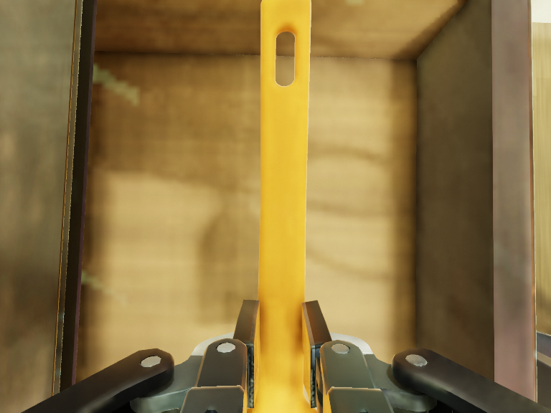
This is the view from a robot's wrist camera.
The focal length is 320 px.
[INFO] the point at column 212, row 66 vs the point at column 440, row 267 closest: point at column 440, row 267
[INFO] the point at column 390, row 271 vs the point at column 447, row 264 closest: point at column 447, row 264
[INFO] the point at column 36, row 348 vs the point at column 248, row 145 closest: point at column 36, row 348
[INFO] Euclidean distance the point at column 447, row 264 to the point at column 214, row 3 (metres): 0.223
